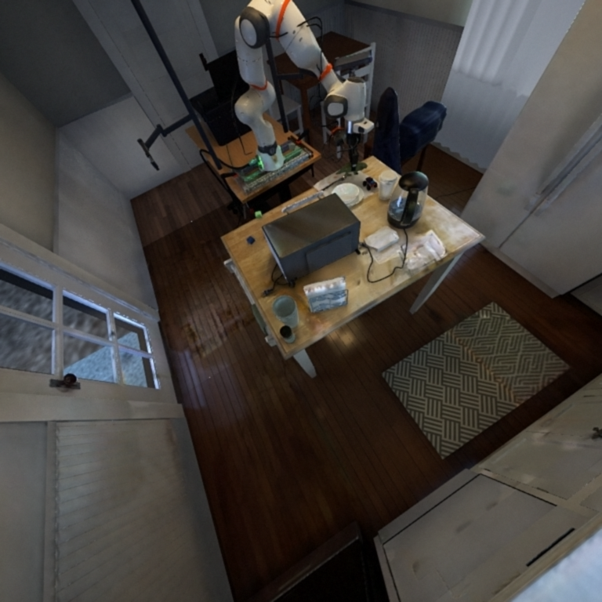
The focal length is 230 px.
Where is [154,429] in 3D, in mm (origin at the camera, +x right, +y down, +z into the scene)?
(-920, 807, 1428)

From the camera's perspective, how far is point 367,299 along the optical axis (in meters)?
0.966

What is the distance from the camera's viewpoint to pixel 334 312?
965 millimetres

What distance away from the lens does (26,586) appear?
68.1 centimetres

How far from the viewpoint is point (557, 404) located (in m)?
1.423

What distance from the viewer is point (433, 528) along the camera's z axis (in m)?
1.011

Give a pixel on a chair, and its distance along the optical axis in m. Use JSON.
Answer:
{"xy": [406, 142], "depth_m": 1.808}

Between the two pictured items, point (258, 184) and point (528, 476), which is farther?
point (258, 184)

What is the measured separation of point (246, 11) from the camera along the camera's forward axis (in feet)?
2.678

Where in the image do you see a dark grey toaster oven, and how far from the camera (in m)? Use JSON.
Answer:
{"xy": [328, 226], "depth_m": 0.908}

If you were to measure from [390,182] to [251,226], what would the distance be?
0.744 metres

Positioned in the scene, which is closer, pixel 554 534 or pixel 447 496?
pixel 554 534

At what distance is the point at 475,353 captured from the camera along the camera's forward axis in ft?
5.308

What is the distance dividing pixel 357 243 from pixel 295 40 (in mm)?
782

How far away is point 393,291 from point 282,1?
1.124 m

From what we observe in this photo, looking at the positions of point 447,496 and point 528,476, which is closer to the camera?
point 528,476

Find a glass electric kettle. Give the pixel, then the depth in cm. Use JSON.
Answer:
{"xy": [411, 205], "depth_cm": 92.2}

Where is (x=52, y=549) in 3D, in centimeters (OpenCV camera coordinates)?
(-82.9, 82.6, 76.0)

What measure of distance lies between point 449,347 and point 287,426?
4.271ft

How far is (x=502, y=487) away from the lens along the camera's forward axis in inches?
39.00
